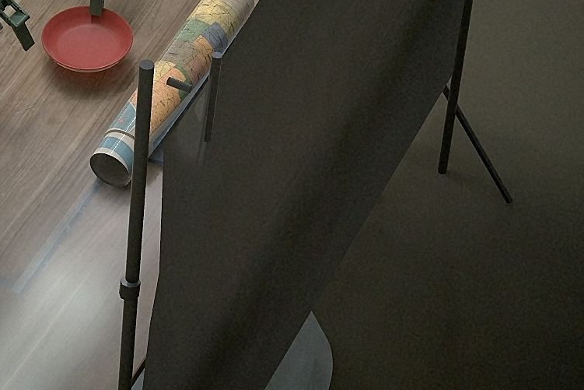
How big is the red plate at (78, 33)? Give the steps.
Physical size ≈ 17.2 cm
Opposite edges: (41, 39), (132, 39)
Size in the image = 132 − 41 = 91 px
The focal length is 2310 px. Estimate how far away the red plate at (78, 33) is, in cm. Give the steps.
Depth = focal length × physical size / size in the image = 2310 × 17.2 / 91 = 436.6 cm
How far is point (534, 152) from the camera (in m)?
5.44
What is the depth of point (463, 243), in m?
5.25
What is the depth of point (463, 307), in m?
5.12
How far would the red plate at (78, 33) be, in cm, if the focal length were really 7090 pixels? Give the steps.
Depth = focal length × physical size / size in the image = 7090 × 17.2 / 91 = 1340.1 cm
